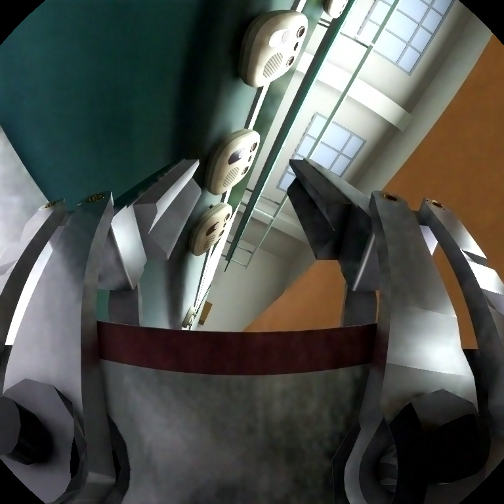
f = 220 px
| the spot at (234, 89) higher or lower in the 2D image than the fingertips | Higher |
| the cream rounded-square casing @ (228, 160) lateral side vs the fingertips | Left |
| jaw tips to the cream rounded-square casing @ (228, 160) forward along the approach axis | 7.4 inches |
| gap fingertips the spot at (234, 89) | 7.7 inches |
